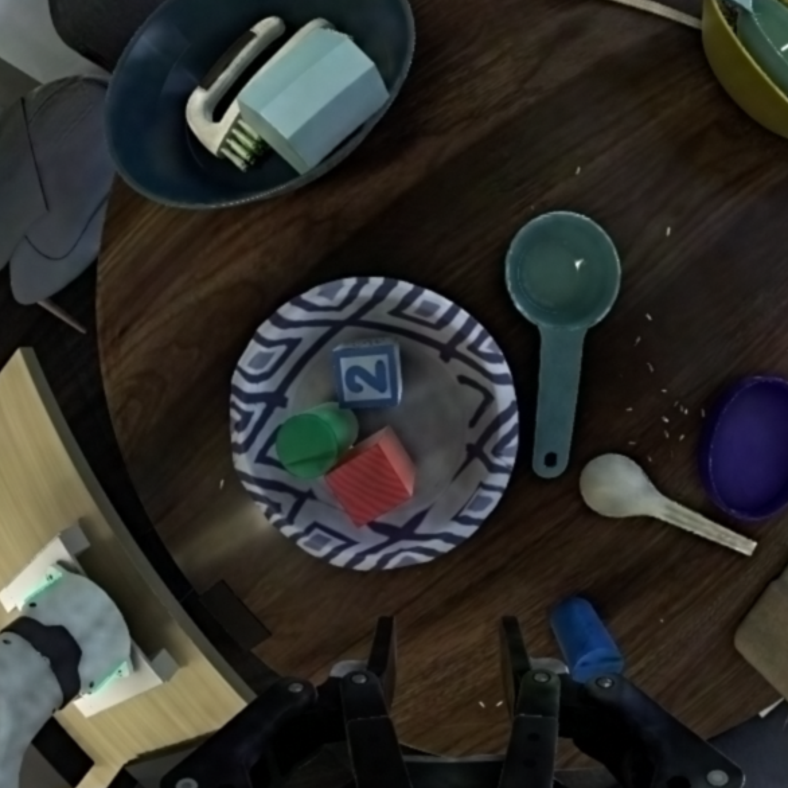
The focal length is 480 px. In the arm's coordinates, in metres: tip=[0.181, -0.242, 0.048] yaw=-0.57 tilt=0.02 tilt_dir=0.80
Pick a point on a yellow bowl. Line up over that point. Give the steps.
Yellow bowl: pixel (725, 65)
Spot straight below the gripper: (444, 538)
Gap right in the image: about 0.183 m
Gap up in the image: about 0.306 m
Image right, in the arm's axes = (cos(yaw), sin(yaw)) = (cos(-0.57), sin(-0.57)) = (0.842, -0.540)
Image up, in the arm's axes = (-sin(yaw), cos(yaw)) = (0.540, 0.842)
Move = gap right * image right + gap up * image up = 0.183 * (0.842, -0.540) + 0.306 * (0.540, 0.842) = (0.319, 0.159) m
Goal = tip + move = (0.181, -0.242) + (0.319, 0.159) = (0.500, -0.083) m
Distance to move = sqrt(0.319^2 + 0.159^2) = 0.356 m
Lined up before the move (within 0.02 m)? 0.356 >= 0.02, so no
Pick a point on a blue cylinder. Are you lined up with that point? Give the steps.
Blue cylinder: pixel (578, 627)
Spot straight below the gripper: (444, 538)
Gap right in the image: about 0.076 m
Gap up in the image: about -0.045 m
Image right, in the arm's axes = (cos(yaw), sin(yaw)) = (cos(-0.57), sin(-0.57)) = (0.842, -0.540)
Image up, in the arm's axes = (-sin(yaw), cos(yaw)) = (0.540, 0.842)
Move = gap right * image right + gap up * image up = 0.076 * (0.842, -0.540) + (-0.045) * (0.540, 0.842) = (0.040, -0.079) m
Goal = tip + move = (0.181, -0.242) + (0.040, -0.079) = (0.221, -0.321) m
Distance to move = sqrt(0.040^2 + (-0.079)^2) = 0.089 m
Lined up (within 0.02 m)? 0.089 >= 0.02, so no
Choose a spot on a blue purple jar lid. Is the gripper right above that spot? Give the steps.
Blue purple jar lid: pixel (748, 425)
Spot straight below the gripper: (444, 538)
Gap right in the image: about 0.199 m
Gap up in the image: about 0.067 m
Image right, in the arm's axes = (cos(yaw), sin(yaw)) = (cos(-0.57), sin(-0.57)) = (0.842, -0.540)
Image up, in the arm's axes = (-sin(yaw), cos(yaw)) = (0.540, 0.842)
Move = gap right * image right + gap up * image up = 0.199 * (0.842, -0.540) + 0.067 * (0.540, 0.842) = (0.204, -0.051) m
Goal = tip + move = (0.181, -0.242) + (0.204, -0.051) = (0.385, -0.293) m
Distance to move = sqrt(0.204^2 + (-0.051)^2) = 0.210 m
Lined up (within 0.02 m)? 0.210 >= 0.02, so no
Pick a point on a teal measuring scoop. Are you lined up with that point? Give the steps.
Teal measuring scoop: pixel (564, 249)
Spot straight below the gripper: (444, 538)
Gap right in the image: about 0.067 m
Gap up in the image: about 0.168 m
Image right, in the arm's axes = (cos(yaw), sin(yaw)) = (cos(-0.57), sin(-0.57)) = (0.842, -0.540)
Image up, in the arm's axes = (-sin(yaw), cos(yaw)) = (0.540, 0.842)
Move = gap right * image right + gap up * image up = 0.067 * (0.842, -0.540) + 0.168 * (0.540, 0.842) = (0.147, 0.105) m
Goal = tip + move = (0.181, -0.242) + (0.147, 0.105) = (0.328, -0.137) m
Distance to move = sqrt(0.147^2 + 0.105^2) = 0.181 m
Lined up (within 0.02 m)? 0.181 >= 0.02, so no
